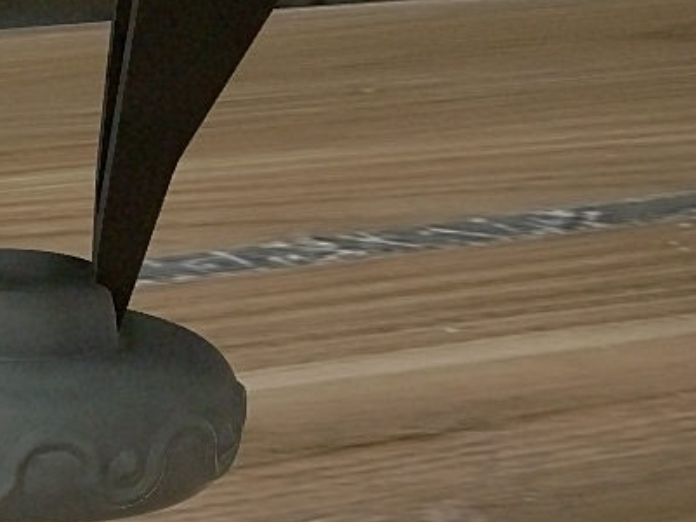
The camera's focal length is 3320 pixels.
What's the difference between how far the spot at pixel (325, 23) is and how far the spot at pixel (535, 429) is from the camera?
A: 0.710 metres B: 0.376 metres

B: 0.376 metres

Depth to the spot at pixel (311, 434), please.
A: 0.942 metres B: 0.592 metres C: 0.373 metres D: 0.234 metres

B: 0.592 metres

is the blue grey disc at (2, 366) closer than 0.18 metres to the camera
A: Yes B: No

B: No

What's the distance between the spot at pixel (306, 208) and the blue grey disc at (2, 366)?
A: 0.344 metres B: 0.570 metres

A: 0.344 metres

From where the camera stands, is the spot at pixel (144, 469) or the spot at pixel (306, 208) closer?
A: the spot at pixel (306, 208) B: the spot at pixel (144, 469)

B: the spot at pixel (144, 469)

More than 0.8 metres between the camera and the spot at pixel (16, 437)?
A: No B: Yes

A: No

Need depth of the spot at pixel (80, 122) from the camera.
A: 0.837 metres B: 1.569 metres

A: 0.837 metres

